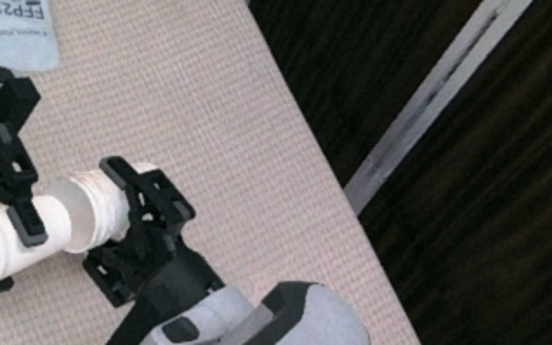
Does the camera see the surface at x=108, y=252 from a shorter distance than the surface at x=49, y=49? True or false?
True.
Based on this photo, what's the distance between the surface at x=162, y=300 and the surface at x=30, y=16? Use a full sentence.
The straight-line distance between the surface at x=162, y=300 and the surface at x=30, y=16 is 53.1 cm.
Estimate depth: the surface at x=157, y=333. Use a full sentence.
Looking through the camera, the surface at x=157, y=333 is about 79.0 cm away.
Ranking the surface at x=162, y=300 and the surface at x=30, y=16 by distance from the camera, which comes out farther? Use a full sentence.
For the surface at x=162, y=300 versus the surface at x=30, y=16, the deeper object is the surface at x=30, y=16.
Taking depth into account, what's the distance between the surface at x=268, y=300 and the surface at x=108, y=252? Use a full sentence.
The surface at x=268, y=300 and the surface at x=108, y=252 sit about 23.3 cm from each other.
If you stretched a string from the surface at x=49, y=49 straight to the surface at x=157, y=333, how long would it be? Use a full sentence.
The surface at x=49, y=49 and the surface at x=157, y=333 sit about 51.5 cm from each other.
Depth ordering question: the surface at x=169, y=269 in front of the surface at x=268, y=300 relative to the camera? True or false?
False.
